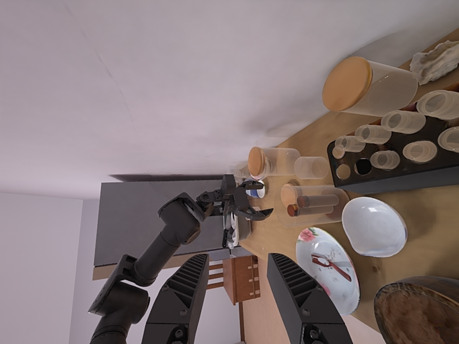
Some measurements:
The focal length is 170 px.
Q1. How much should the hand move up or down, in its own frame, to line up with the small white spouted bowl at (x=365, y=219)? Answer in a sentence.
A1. The gripper's vertical error to the small white spouted bowl at (x=365, y=219), expressed in its own frame, is 6.1 centimeters down.

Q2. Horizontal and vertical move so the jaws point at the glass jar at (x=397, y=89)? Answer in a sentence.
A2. The end effector points straight at the glass jar at (x=397, y=89) after shifting 27.2 centimeters right and 19.3 centimeters up.

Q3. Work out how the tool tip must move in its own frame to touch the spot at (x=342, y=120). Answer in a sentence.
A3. For the jaws to reach the spot at (x=342, y=120), they need to travel 28.3 centimeters right, 16.4 centimeters up and 30.9 centimeters forward.

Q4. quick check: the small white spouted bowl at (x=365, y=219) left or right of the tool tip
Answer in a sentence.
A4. Horizontally, the small white spouted bowl at (x=365, y=219) is offset from the gripper to the right.

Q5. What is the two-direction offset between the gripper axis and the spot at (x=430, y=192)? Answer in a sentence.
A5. You point straight at the spot at (x=430, y=192) after moving 32.7 centimeters right and 2.3 centimeters up.

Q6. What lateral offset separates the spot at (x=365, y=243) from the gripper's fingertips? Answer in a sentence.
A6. I need to move sideways to line up with the spot at (x=365, y=243), and the move is 28.3 centimeters right.

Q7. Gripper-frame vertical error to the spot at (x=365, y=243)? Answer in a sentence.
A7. For the arm to point straight at the spot at (x=365, y=243), its up/down shift in gripper coordinates is 10.8 centimeters down.

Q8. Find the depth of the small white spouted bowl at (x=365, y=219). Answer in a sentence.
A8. The photo places the small white spouted bowl at (x=365, y=219) at a depth of 37.0 centimeters.

